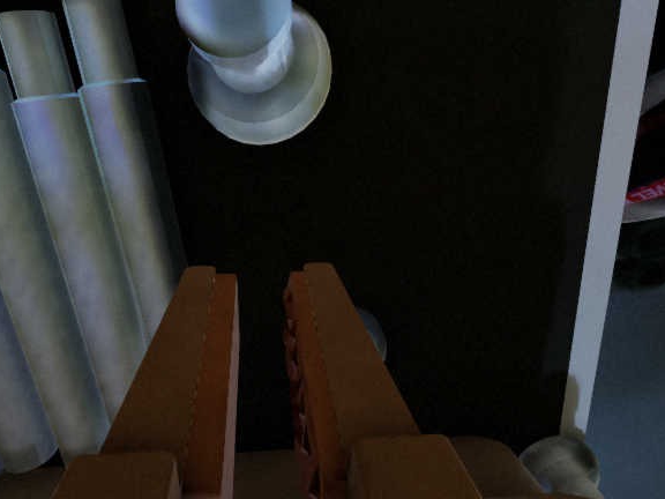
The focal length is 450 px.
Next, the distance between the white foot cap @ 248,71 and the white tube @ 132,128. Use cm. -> They're about 4.6 cm apart.
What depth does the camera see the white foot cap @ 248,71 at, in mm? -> The white foot cap @ 248,71 sits about 82 mm away.
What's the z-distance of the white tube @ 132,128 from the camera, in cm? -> Roughly 11.1 cm.
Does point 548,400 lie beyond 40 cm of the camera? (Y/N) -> N
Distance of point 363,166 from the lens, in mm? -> Point 363,166 sits about 141 mm away.
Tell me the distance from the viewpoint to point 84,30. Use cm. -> 10.2 cm.
